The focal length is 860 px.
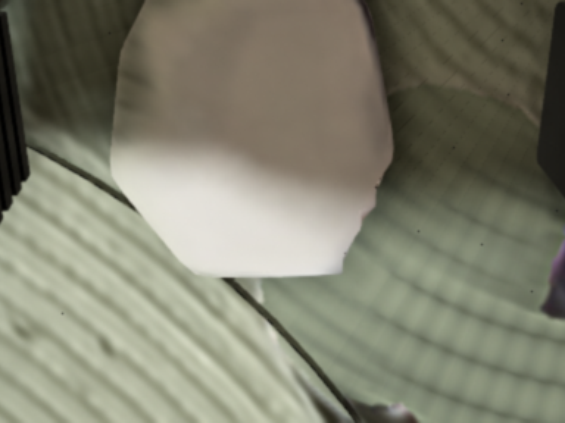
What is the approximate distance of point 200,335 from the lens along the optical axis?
0.482 feet

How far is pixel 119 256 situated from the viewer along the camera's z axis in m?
0.146

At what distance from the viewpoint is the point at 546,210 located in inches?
5.89

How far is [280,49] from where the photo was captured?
0.140 meters

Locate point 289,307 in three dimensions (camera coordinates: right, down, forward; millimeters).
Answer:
(1, 17, 150)

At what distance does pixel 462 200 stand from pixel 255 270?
0.125 feet

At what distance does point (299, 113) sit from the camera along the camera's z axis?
0.140 metres

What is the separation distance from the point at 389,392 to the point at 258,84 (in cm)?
5.8

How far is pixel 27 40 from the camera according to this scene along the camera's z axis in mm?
146

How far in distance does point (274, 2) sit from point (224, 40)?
0.010 meters

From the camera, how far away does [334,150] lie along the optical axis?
0.462 ft

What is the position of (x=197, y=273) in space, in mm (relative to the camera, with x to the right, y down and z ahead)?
(-14, 11, 146)

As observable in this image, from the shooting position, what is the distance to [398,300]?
15.0cm

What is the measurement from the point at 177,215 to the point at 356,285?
3.4 cm
